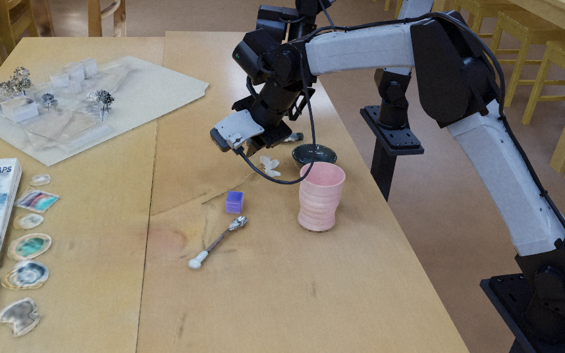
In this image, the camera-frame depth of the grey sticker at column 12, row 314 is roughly 27.8 inches.
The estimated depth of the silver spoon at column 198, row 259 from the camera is 31.8 inches.
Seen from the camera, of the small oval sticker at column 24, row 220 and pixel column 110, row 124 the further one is pixel column 110, row 124.
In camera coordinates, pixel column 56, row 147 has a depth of 42.1 inches.
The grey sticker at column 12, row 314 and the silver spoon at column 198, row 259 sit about 10.5 inches from each other.
